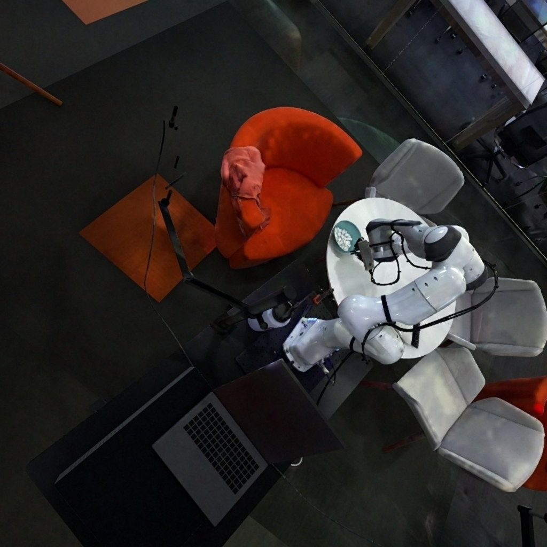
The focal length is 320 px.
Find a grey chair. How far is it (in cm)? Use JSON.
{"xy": [485, 424], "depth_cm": 196.4}
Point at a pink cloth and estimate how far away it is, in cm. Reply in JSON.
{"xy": [239, 166], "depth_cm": 141.3}
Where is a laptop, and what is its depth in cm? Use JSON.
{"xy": [272, 405], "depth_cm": 95.8}
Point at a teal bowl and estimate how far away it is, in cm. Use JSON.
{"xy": [345, 224], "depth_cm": 166.0}
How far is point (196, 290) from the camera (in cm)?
205.1
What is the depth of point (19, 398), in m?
1.563
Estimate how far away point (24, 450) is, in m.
1.522
